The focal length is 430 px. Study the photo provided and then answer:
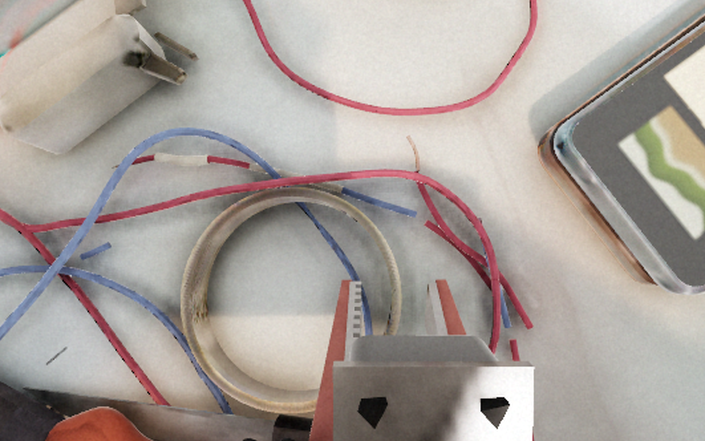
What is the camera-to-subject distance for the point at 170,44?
0.589ft

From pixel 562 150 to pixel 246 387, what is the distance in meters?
0.152

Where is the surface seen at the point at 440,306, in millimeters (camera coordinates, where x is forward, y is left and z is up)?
(140, -29, -28)

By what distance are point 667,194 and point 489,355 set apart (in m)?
0.140

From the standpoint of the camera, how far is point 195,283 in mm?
170

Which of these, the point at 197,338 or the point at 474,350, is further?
the point at 197,338

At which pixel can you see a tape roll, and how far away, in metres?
[197, 335], 0.165 metres

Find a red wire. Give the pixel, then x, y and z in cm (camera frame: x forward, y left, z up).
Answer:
(430, 205), at (17.8, -3.3, 0.6)

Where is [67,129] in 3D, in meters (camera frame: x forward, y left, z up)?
(0.179, 0.115, 0.037)

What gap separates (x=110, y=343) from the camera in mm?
179

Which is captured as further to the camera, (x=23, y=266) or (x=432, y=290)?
(x=23, y=266)

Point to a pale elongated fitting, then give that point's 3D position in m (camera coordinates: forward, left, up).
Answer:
[137, 59], at (0.173, 0.085, 0.064)

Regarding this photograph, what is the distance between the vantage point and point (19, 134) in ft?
0.546

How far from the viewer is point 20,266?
17.7 centimetres

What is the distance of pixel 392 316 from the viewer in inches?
6.22

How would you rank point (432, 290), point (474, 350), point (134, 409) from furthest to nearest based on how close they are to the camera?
point (134, 409) > point (432, 290) > point (474, 350)

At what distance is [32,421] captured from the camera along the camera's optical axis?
164 mm

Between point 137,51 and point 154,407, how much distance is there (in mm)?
138

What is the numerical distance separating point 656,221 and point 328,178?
4.93 inches

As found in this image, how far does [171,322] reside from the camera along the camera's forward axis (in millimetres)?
176
